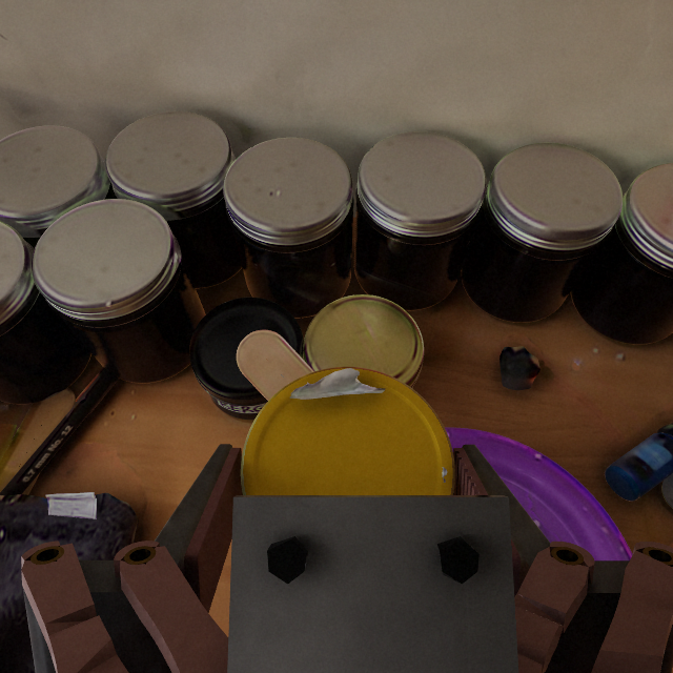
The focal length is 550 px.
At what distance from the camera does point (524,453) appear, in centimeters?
The range from the camera to point (524,453) is 26.9 cm.
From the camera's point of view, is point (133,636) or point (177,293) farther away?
Between point (177,293) and point (133,636), the more distant from the lens is point (177,293).
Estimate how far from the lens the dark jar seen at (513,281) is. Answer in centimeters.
The distance between the lens and the dark jar seen at (513,281) is 33.8 cm.
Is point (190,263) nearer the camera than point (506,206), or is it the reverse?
Between point (190,263) and point (506,206), the one closer to the camera is point (506,206).
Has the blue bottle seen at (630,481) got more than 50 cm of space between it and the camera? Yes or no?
No
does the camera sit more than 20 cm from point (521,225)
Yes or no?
Yes
